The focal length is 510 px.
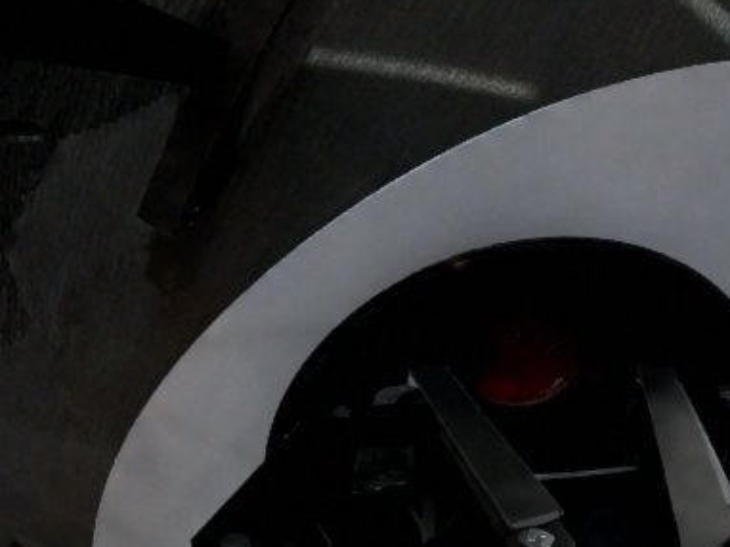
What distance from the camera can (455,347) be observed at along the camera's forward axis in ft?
0.645

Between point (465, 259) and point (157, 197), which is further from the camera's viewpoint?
point (157, 197)

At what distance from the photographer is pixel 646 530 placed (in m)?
0.069

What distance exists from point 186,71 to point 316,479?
29.42 inches

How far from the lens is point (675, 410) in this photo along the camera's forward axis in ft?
0.291

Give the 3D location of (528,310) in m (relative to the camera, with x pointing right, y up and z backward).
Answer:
(0.052, -0.012, -0.154)

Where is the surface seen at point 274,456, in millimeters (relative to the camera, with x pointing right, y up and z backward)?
(-19, -37, -97)

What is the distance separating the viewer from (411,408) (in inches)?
4.48

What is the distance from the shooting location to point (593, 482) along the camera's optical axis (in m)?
0.086

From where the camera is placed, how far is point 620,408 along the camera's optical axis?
0.404 feet

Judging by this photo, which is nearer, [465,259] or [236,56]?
[465,259]

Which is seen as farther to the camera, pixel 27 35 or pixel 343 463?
pixel 27 35

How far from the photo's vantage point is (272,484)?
8.8cm

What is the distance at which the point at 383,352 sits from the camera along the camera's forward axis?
0.628ft

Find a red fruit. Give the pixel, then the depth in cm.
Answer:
(518, 358), 15.4 cm

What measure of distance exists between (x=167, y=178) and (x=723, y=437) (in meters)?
0.898

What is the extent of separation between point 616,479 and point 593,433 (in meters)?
0.129
